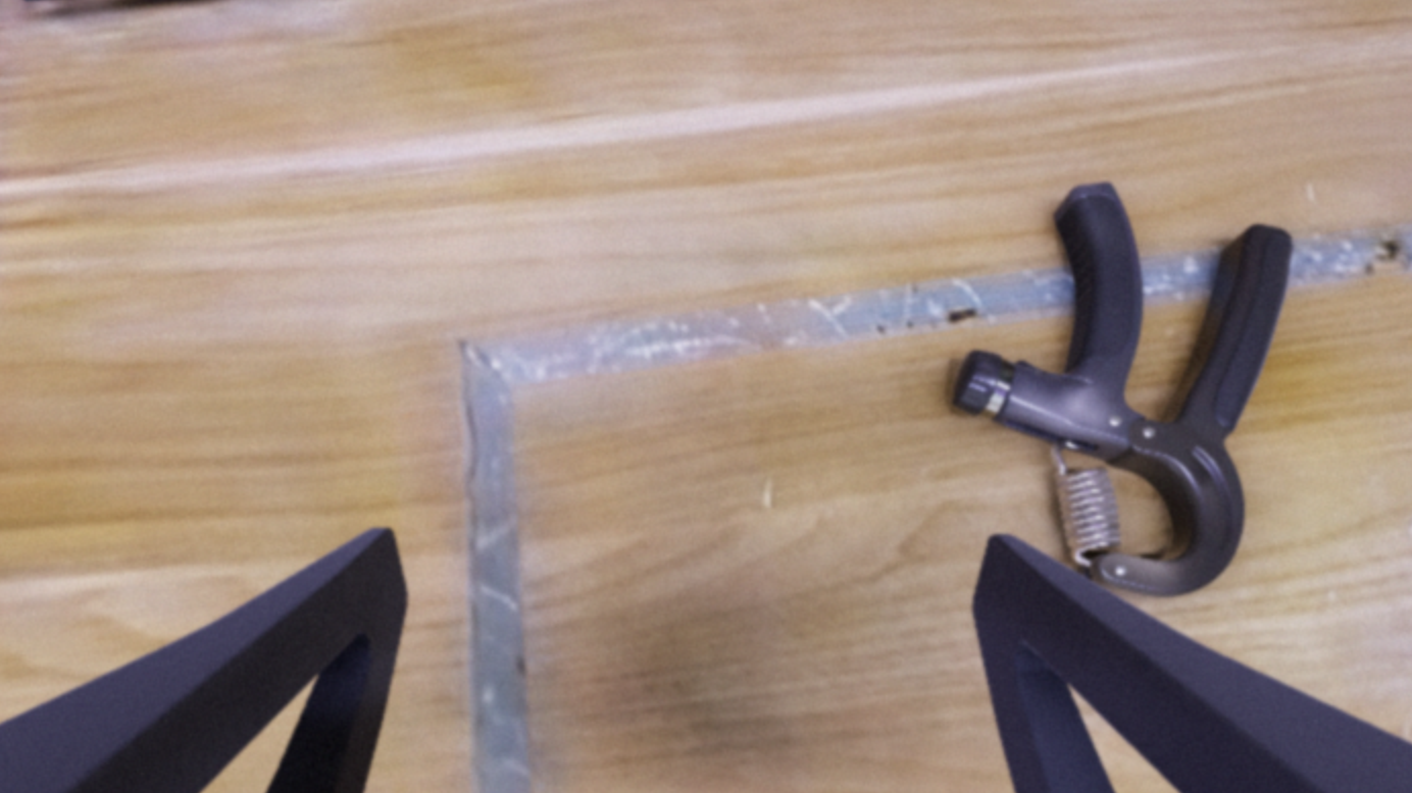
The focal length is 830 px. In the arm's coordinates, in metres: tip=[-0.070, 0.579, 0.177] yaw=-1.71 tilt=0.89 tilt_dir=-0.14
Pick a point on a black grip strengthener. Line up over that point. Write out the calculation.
Black grip strengthener: at (994, 384)
Spot straight below the gripper: (680, 645)
Gap right in the picture ≈ 0.107 m
Gap up in the picture ≈ 0.087 m
Picture right, in the arm's axes = (cos(yaw), sin(yaw)) = (cos(-1.71), sin(-1.71)) = (-0.139, -0.990)
Picture up, in the arm's axes = (-sin(yaw), cos(yaw)) = (0.990, -0.139)
Move = gap right * picture right + gap up * picture up = 0.107 * (-0.139, -0.990) + 0.087 * (0.990, -0.139) = (0.071, -0.118) m
Target = tip + move = (-0.070, 0.579) + (0.071, -0.118) = (0.001, 0.461) m
Distance to move = sqrt(0.071^2 + (-0.118)^2) = 0.138 m
Already lined up (within 0.02 m)? 0.138 >= 0.02, so no
